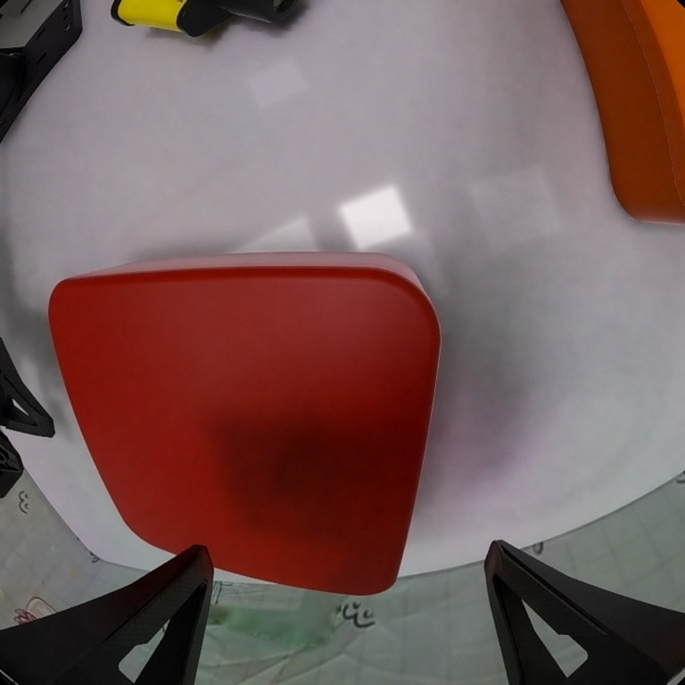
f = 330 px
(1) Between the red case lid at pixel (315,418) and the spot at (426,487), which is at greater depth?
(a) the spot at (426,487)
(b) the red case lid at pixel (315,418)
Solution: a
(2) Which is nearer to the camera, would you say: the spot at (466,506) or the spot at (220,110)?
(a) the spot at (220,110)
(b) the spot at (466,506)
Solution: a
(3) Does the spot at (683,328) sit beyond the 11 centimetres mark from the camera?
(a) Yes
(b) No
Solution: a
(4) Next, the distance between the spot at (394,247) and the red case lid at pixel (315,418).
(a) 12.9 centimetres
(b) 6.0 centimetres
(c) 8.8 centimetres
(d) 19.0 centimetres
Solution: c
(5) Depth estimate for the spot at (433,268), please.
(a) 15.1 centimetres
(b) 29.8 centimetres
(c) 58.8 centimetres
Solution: a
